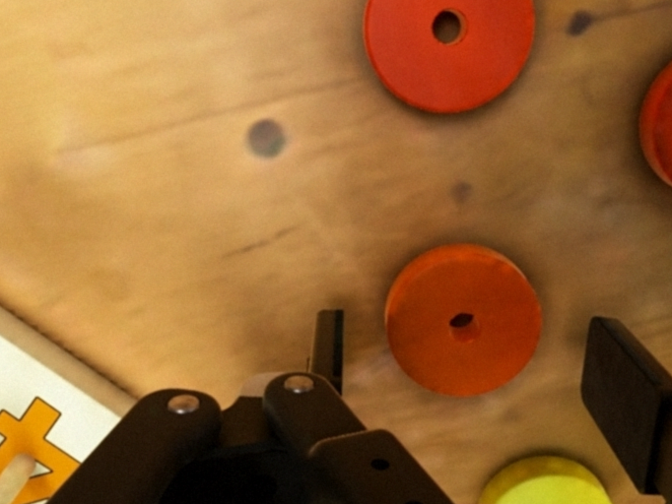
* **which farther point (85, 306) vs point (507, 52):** point (85, 306)
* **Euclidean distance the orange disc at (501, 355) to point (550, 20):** 8.1 centimetres
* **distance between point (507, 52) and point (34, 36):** 10.8 centimetres
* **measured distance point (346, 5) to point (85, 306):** 10.0 centimetres
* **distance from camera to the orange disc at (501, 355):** 17.3 centimetres
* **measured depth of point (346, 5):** 15.8 centimetres
